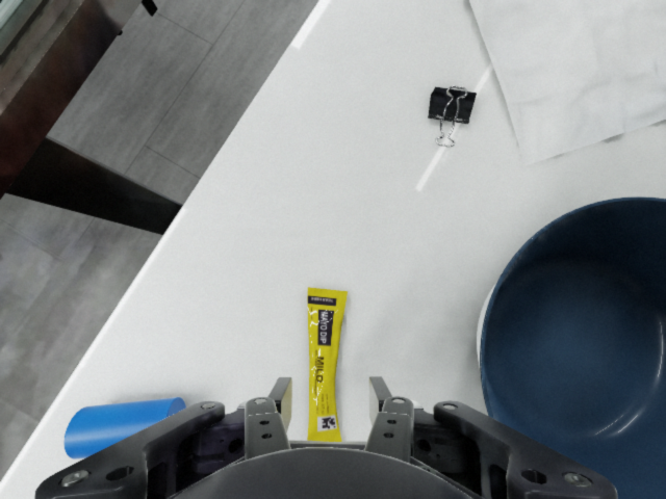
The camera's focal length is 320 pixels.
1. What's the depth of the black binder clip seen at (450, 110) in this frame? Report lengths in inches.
9.4 in.
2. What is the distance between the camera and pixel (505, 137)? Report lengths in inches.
I'd say 9.5 in.
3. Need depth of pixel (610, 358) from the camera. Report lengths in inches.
About 8.6 in.
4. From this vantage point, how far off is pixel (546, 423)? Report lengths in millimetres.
Pixel (546, 423) sits about 214 mm away.
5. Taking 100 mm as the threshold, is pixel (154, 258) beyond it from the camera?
yes
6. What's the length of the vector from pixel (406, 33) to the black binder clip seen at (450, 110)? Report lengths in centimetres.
Roughly 7.3 cm.
